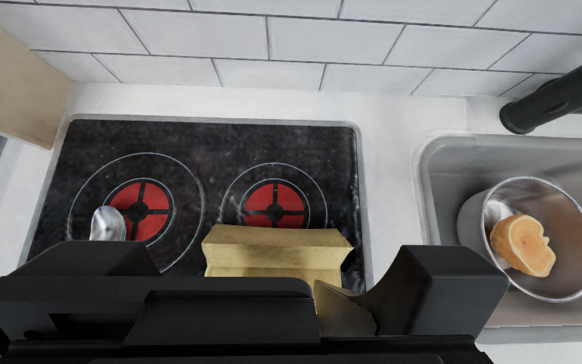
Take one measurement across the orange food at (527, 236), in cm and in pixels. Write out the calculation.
Real span ≈ 5.7 cm
Edges: (512, 267), (536, 219)
Span in pixels = sqrt((536 - 512)^2 + (267 - 219)^2) = 54 px
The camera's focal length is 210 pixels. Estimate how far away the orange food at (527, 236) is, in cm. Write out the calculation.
Depth = focal length * real span / span in pixels = 210 * 5.7 / 54 = 22.2 cm
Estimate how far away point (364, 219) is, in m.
0.180
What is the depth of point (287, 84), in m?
0.207
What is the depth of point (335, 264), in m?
0.155
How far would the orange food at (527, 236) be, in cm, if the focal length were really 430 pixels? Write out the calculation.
Depth = focal length * real span / span in pixels = 430 * 5.7 / 54 = 45.4 cm
